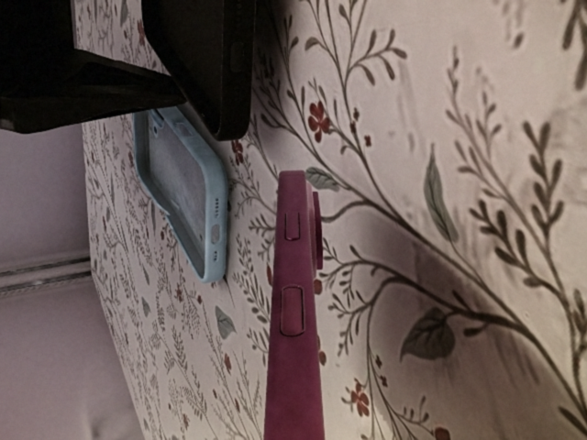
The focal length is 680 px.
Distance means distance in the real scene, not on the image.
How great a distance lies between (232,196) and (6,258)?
677 millimetres

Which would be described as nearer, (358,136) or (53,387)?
(358,136)

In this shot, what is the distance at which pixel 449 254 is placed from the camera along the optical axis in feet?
0.621

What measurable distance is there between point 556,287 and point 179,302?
362mm

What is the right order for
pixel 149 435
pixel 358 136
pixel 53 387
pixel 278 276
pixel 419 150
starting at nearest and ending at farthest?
1. pixel 278 276
2. pixel 419 150
3. pixel 358 136
4. pixel 149 435
5. pixel 53 387

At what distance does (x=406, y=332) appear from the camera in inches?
8.50

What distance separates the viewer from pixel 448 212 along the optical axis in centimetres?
18.7

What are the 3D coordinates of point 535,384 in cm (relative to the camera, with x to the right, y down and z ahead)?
(5.9, 4.0, 16.7)

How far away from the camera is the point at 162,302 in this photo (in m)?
0.534

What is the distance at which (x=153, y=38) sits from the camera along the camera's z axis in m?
0.370

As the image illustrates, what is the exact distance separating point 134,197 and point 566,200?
1.525 feet

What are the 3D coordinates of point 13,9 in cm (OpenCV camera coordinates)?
(-12.2, -9.2, 29.4)

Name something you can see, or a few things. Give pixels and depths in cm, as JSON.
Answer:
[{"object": "light blue phone case", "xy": [170, 183], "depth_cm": 44.2}]

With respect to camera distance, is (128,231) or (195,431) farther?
(128,231)

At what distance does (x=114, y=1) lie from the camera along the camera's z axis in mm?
523

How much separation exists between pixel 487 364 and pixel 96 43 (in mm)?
530

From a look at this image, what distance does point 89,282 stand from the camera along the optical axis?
0.956 m

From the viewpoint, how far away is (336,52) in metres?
0.228
